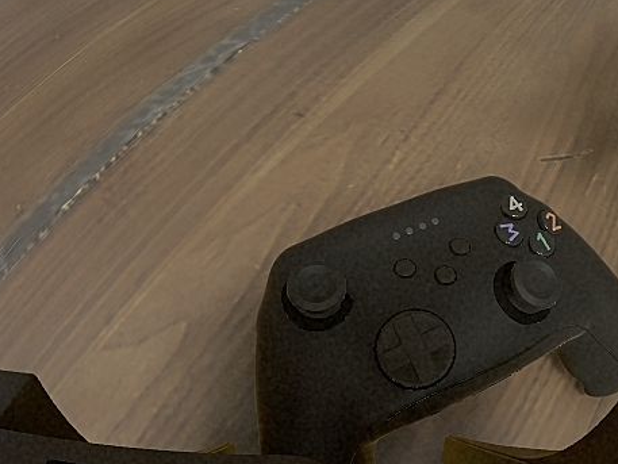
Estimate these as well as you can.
Pixel x=487, y=42 is farther from the camera than pixel x=406, y=337 by 14 cm.
The depth gap between pixel x=153, y=165 and the farther pixel x=495, y=34 is 5 cm.
In this image, the depth of the black controller near x=490, y=283 is roughly 14 cm.
Of pixel x=395, y=127 and pixel x=180, y=15, the camera is farther from pixel x=180, y=15.
The real-world distance between pixel x=395, y=127 and the black controller near x=490, y=283 is approximately 12 cm.
Seen from the camera, pixel x=487, y=250 lies at a depth of 15 cm.
